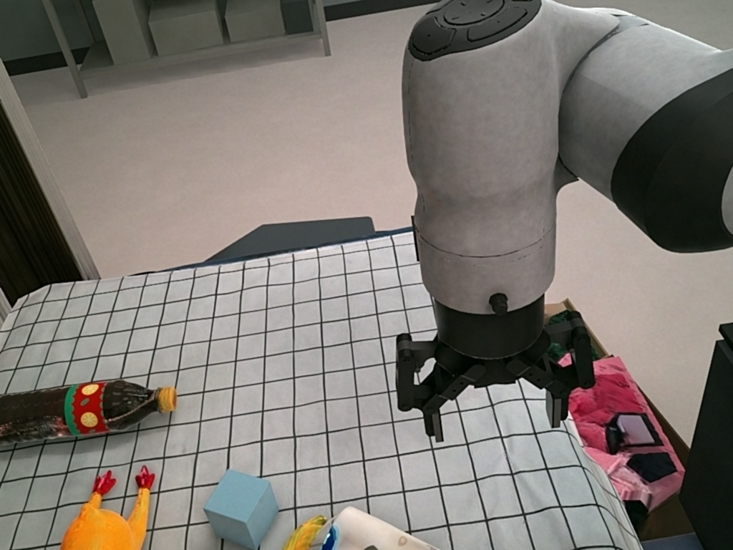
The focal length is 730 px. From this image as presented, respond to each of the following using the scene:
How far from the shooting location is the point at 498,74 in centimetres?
36.2

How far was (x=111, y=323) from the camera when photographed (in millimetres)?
1043

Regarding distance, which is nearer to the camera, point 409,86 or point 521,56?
point 521,56

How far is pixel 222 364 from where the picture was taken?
94.8 cm

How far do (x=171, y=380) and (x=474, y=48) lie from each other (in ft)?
2.291

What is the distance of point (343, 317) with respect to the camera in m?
0.988

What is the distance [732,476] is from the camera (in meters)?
0.888

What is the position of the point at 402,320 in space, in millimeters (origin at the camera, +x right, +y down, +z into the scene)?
(48, 60, 969)

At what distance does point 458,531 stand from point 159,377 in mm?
438

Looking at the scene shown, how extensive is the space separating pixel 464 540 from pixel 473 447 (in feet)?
0.360

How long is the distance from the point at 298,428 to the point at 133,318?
13.50 inches

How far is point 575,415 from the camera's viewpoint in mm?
1289

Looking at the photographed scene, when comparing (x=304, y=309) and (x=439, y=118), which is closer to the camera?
(x=439, y=118)

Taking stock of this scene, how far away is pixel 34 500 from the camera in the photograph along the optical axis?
2.683 ft

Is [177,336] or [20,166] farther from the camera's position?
[20,166]

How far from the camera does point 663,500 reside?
1272 mm

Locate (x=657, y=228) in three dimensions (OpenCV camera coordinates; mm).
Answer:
(147, -24, 371)
